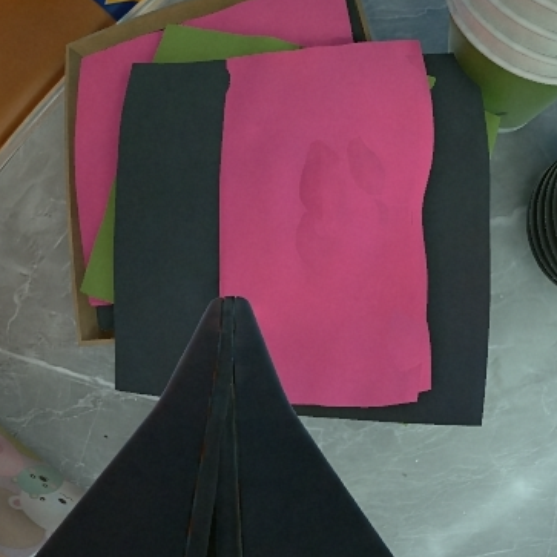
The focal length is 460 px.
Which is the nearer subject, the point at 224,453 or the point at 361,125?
the point at 224,453

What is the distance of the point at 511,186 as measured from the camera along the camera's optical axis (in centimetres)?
26.2

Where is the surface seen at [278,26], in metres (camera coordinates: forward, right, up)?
(0.244, 0.002, 0.147)

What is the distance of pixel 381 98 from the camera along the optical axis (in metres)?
0.213

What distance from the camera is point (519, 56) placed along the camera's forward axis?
15.7 cm

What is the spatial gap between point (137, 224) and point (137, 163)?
34mm

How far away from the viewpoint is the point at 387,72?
0.212 meters

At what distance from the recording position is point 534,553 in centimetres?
25.1

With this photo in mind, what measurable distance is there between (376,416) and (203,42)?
224 millimetres

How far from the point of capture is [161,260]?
0.792 ft

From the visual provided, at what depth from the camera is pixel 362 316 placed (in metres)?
0.208

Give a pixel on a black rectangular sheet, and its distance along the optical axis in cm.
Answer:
(148, 327), 24.5 cm

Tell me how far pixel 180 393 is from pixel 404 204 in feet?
0.564

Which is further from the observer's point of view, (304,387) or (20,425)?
(20,425)

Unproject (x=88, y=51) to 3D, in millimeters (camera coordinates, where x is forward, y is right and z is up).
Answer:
(287, -136, 165)

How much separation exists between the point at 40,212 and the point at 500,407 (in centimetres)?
36.7

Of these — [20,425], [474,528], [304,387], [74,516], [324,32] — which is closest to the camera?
[74,516]

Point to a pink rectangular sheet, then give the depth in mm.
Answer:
(332, 244), 213 mm

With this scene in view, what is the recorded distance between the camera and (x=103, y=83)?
0.268 meters
